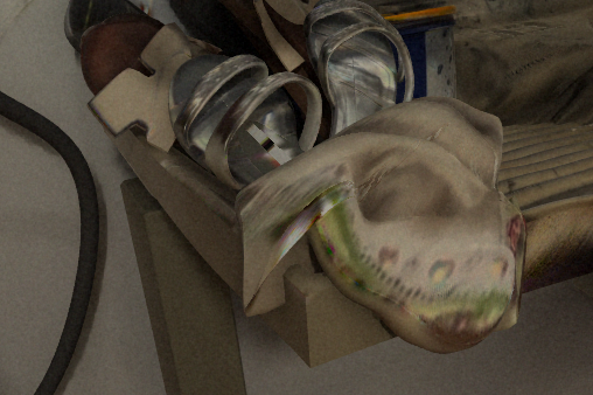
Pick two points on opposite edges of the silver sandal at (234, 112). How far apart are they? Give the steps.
True span ≈ 10.1 cm
Opposite edges: (181, 145), (298, 74)
Span in pixels = √((298 − 181)² + (145 − 74)²) = 137 px
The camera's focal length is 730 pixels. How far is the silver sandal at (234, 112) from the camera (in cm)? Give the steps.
Depth = focal length × true span / span in pixels = 730 × 10.1 / 137 = 53.8 cm
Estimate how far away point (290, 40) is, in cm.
63.9
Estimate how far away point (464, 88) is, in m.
0.83
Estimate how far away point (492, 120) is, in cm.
39.3
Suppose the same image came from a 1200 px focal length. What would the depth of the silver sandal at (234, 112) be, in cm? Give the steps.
Depth = focal length × true span / span in pixels = 1200 × 10.1 / 137 = 88.5 cm
